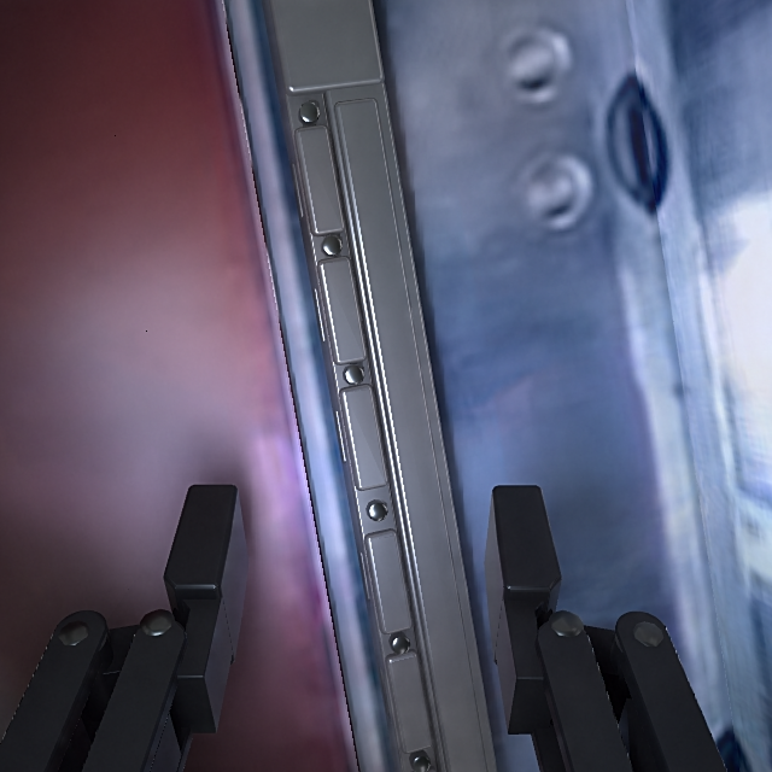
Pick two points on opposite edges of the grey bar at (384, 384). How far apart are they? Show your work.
True size ≈ 2.0 cm
Edges: (329, 394), (432, 376)
Size in the image = √((432 − 329)² + (394 − 376)²) = 105 px
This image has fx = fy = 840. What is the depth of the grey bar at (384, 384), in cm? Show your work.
Distance = focal length × true size / size in the image = 840 × 2.0 / 105 = 16.0 cm
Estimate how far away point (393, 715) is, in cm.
15.6
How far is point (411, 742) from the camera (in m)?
0.156
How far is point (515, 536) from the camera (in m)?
0.119
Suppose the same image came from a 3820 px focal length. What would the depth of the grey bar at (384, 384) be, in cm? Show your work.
Distance = focal length × true size / size in the image = 3820 × 2.0 / 105 = 72.8 cm
